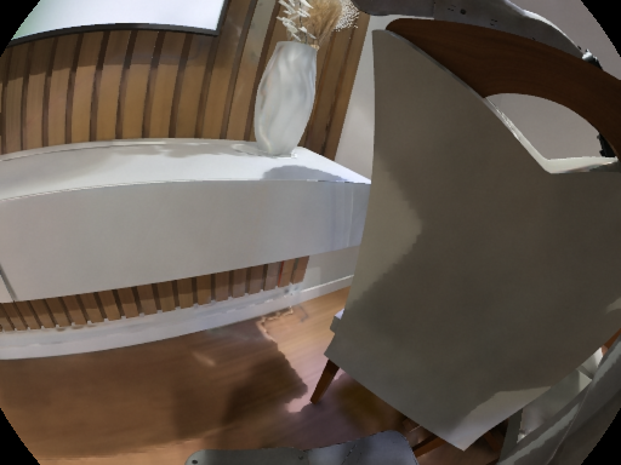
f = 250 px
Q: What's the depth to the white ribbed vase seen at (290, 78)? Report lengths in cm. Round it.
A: about 42 cm
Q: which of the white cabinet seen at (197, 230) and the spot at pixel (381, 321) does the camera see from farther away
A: the spot at pixel (381, 321)
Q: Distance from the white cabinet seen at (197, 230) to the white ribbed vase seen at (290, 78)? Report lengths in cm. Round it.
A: about 34 cm
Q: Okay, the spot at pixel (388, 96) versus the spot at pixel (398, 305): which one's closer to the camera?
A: the spot at pixel (388, 96)
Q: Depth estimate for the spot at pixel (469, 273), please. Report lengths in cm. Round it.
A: about 28 cm
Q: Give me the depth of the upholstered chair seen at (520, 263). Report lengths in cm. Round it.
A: about 22 cm
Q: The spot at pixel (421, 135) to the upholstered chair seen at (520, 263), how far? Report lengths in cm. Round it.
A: about 20 cm
